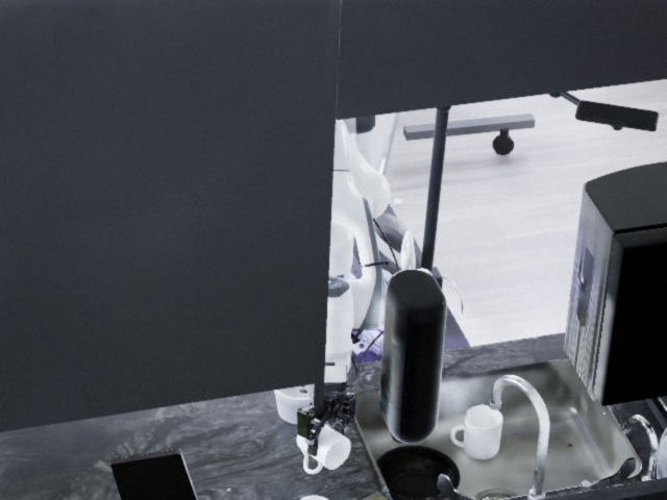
- the white mug seen at (x=327, y=449) to the spot at pixel (x=314, y=305) depth separation: 1.9 feet.
- viewer distance to the spot at pixel (x=237, y=108): 11.3 feet.
- the spot at pixel (x=3, y=420) distance to camera: 12.1 feet.
